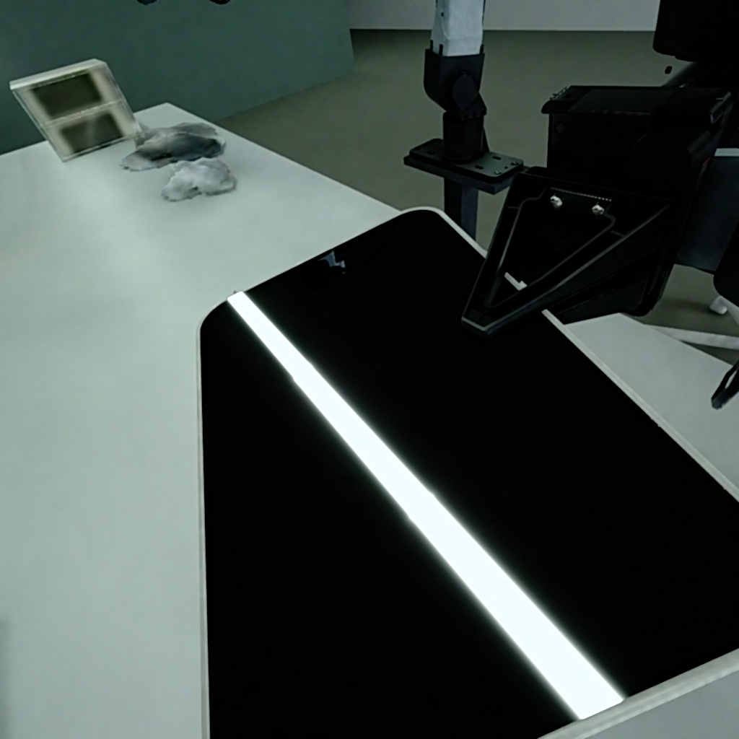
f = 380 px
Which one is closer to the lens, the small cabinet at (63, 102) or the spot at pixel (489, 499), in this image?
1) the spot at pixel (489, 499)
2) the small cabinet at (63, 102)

1

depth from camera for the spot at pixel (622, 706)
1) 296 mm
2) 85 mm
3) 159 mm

2

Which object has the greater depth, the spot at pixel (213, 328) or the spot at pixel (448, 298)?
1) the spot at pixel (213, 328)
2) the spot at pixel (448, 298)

1

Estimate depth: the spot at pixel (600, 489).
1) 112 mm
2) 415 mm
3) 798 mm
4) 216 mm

1

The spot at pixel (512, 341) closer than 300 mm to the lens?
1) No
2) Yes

2

